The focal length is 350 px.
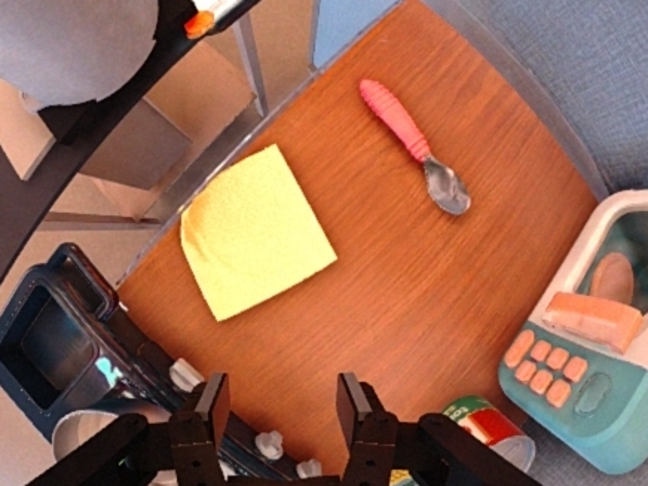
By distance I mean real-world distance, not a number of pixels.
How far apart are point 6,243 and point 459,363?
45.9 cm

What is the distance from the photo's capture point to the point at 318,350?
275 mm

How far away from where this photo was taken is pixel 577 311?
0.22 metres

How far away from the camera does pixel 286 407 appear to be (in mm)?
275

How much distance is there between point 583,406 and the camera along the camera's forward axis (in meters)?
0.17

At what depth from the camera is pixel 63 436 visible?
0.17 meters

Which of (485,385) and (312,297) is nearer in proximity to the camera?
(312,297)

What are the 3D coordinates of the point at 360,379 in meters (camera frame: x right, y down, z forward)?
(0.033, 0.117, 0.280)

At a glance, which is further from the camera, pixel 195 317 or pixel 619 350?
pixel 195 317

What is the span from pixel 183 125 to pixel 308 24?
547mm

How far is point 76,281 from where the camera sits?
226mm

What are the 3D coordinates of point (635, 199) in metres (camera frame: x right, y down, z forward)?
(0.306, -0.029, 0.240)

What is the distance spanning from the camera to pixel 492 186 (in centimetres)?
28.2

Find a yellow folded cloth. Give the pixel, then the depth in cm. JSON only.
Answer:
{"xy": [266, 235], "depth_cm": 26.0}

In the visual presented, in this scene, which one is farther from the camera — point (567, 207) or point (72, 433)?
point (567, 207)

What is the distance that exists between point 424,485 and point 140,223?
0.86 metres

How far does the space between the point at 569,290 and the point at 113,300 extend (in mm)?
382

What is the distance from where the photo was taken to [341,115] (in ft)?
0.88

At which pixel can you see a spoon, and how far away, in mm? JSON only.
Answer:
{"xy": [443, 180], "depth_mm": 277}
